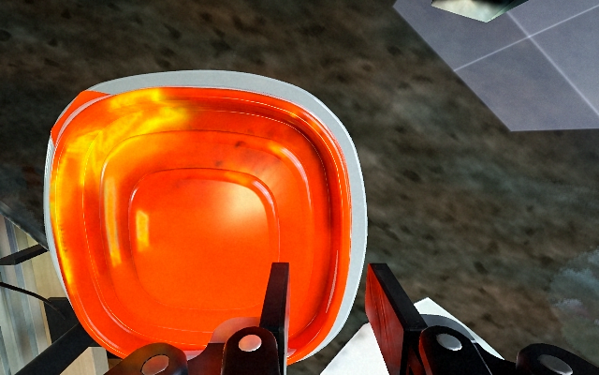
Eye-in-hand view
How much distance lies between the point at (131, 275) and the orange lid at pixel (172, 174), point to point in centimetres? No need to be exact. -> 6 centimeters
I need to know which of the point at (175, 149) and the point at (74, 318) is farther from the camera. -> The point at (74, 318)
Which sits further from the lens, the point at (256, 206) or the point at (568, 303)? -> The point at (568, 303)
Is the orange lid at pixel (172, 174) more remote from the camera than the point at (291, 5)? -> No
